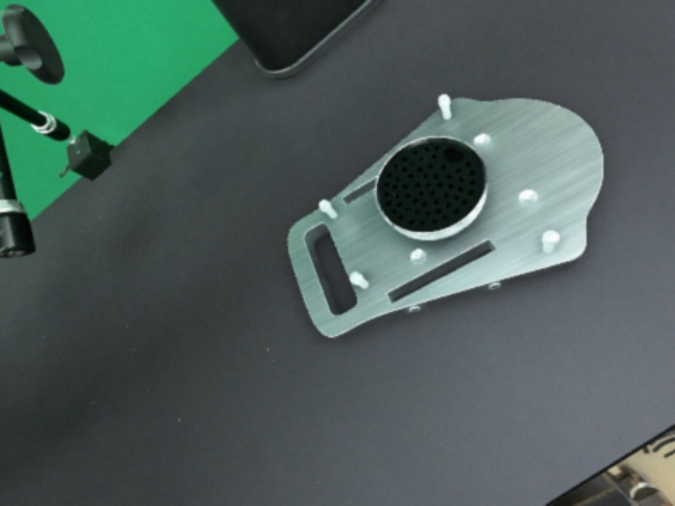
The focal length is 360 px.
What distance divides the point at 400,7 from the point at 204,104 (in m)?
0.315

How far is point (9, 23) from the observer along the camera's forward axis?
35.8 cm

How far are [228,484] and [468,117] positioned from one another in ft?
1.321

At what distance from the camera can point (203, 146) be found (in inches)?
20.55

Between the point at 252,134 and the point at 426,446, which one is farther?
the point at 252,134

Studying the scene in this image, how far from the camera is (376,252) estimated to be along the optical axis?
0.320 meters

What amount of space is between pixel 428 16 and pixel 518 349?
39.6 centimetres

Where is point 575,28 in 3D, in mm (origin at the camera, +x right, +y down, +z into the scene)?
(234, -220, 340)

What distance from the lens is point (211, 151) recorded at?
1.674 feet

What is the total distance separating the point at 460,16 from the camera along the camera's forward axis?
40.7 cm

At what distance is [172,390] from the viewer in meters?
0.391

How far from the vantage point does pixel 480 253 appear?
303 millimetres

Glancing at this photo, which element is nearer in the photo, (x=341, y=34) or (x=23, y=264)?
(x=341, y=34)

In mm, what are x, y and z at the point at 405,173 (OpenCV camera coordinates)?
(58, -67, 296)

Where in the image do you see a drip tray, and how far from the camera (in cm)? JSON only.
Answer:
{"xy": [473, 215], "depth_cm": 26.1}

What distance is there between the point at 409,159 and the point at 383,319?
14.0cm

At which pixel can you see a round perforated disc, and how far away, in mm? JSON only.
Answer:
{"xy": [433, 145], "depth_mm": 294}

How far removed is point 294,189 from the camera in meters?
0.420

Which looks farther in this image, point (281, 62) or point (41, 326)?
point (41, 326)
